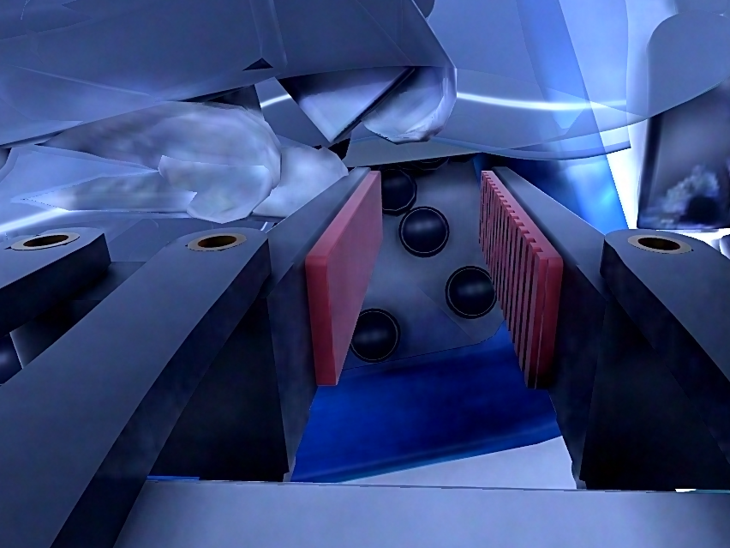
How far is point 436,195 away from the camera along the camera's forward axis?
141mm

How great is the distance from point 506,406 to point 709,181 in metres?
0.10

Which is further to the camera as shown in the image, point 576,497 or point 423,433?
point 423,433

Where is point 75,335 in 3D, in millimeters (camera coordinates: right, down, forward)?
(-19, 4, 32)

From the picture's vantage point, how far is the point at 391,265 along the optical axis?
5.53 inches

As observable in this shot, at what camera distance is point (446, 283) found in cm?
13.2

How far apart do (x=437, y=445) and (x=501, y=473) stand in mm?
46

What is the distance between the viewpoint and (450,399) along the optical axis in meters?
0.12

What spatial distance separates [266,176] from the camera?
98 mm

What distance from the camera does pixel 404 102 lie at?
3.71 inches

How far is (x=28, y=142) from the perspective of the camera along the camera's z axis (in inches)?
3.98

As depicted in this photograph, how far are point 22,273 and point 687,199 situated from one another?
0.518 feet

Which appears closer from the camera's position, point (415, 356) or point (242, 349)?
point (242, 349)

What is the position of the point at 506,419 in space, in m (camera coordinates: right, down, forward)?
(0.034, 0.034, 0.100)

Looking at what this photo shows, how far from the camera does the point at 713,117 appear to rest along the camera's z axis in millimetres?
118

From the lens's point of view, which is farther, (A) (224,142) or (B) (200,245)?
(A) (224,142)
